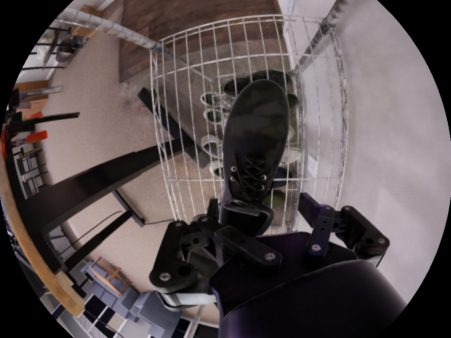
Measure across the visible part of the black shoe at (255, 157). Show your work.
Actual size ≈ 9.0 cm
Edge pixels: (222, 152), (280, 161)
Size in pixels = √((280 − 222)² + (161 − 152)²) = 59 px
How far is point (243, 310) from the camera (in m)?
0.033
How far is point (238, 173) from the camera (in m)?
0.210
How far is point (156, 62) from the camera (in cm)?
28.6
